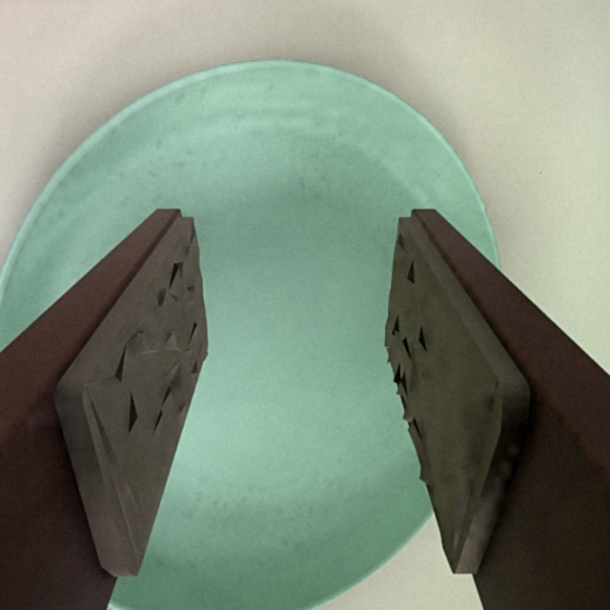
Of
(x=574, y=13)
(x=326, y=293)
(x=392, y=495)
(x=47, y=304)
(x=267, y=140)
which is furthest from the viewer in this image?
(x=574, y=13)

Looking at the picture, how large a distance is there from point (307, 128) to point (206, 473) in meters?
0.131

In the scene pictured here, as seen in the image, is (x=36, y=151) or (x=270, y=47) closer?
(x=36, y=151)

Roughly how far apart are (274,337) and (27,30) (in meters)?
0.121

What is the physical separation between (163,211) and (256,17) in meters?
0.130

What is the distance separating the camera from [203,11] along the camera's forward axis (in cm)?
15.2

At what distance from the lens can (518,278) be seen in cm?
25.1

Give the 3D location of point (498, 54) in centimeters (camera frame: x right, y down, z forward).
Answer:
(9.3, -12.0, 22.1)

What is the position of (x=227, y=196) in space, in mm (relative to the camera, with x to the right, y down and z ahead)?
(-27, -38, 160)

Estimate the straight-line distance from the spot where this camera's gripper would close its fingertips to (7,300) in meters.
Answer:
0.084

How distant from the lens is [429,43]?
200mm

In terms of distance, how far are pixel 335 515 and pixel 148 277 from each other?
0.591 ft

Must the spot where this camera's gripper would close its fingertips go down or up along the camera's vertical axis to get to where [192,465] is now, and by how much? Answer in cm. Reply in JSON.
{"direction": "down", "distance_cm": 6.2}

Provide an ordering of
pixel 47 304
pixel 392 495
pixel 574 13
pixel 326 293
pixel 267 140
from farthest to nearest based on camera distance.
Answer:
1. pixel 574 13
2. pixel 392 495
3. pixel 326 293
4. pixel 267 140
5. pixel 47 304

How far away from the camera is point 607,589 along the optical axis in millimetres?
24

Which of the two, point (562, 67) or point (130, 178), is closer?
point (130, 178)

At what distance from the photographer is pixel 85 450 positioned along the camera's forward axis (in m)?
0.034

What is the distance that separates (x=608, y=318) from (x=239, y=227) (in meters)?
0.266

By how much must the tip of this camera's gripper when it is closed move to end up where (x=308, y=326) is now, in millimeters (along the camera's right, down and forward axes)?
(3, 12, 112)

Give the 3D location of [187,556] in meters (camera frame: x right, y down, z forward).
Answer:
(-0.042, 0.090, 0.165)

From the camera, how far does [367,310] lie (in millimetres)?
197

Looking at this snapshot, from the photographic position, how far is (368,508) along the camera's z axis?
204 millimetres

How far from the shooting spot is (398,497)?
0.676 feet

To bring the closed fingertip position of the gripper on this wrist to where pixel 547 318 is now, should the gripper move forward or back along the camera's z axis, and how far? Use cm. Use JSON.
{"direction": "back", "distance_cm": 3.2}

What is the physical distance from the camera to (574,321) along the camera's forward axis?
0.931ft

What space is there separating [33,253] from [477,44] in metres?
0.207

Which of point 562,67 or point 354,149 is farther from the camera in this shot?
point 562,67
